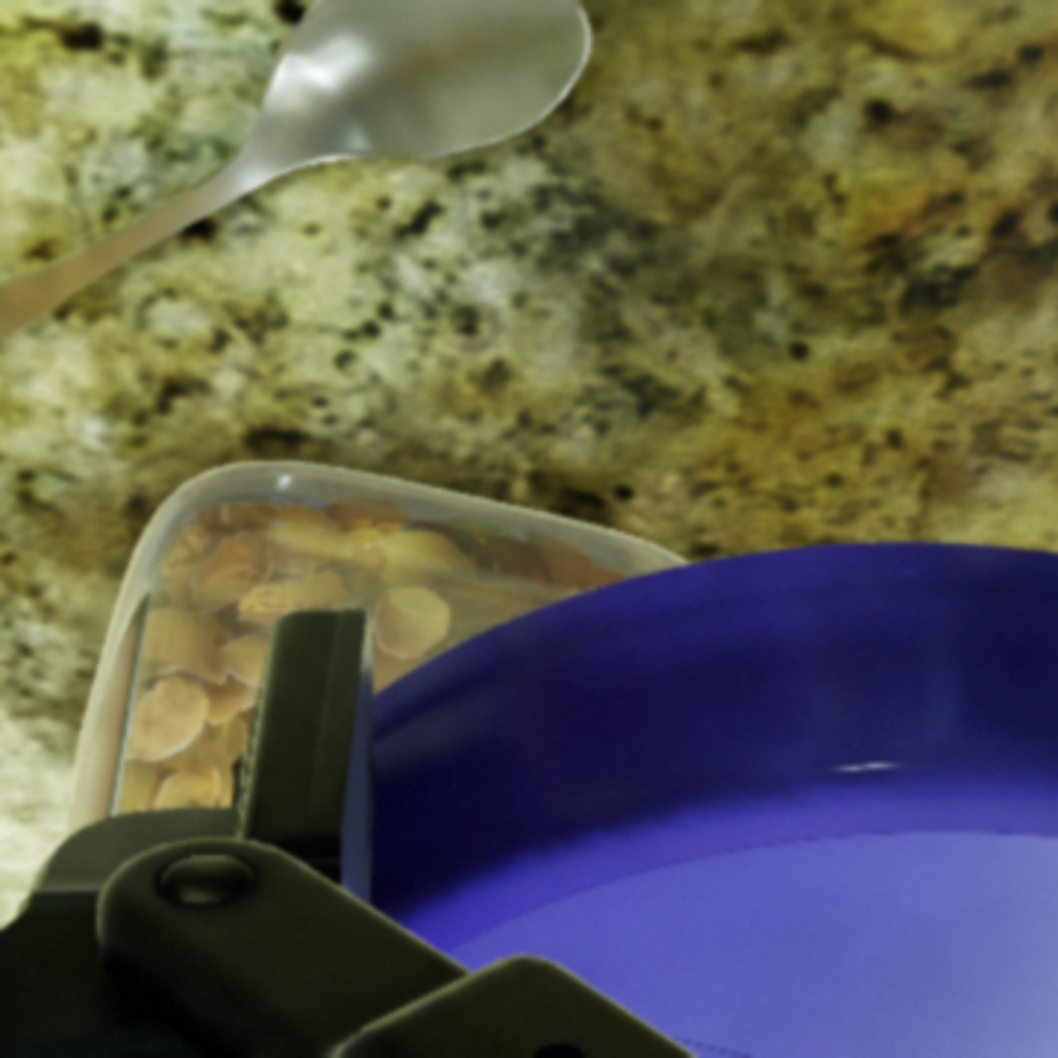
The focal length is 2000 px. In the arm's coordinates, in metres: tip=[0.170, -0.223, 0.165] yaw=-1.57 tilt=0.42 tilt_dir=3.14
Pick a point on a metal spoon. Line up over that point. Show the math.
Metal spoon: at (377, 72)
Where the gripper would land: above the image
Error right in the image ≈ -0.051 m
Error up in the image ≈ -0.043 m
Image right, in the arm's axes = (cos(yaw), sin(yaw)) = (cos(-1.57), sin(-1.57)) = (0.001, -1.000)
Image up, in the arm's axes = (-sin(yaw), cos(yaw)) = (1.000, 0.001)
Move = error right * image right + error up * image up = -0.051 * (0.001, -1.000) + (-0.043) * (1.000, 0.001) = (-0.043, 0.051) m
New position = tip + move = (0.170, -0.223) + (-0.043, 0.051) = (0.127, -0.172) m
Length of the move = sqrt((-0.043)^2 + 0.051^2) = 0.067 m
Lined up to begin with (within 0.02 m)? 0.067 >= 0.02, so no
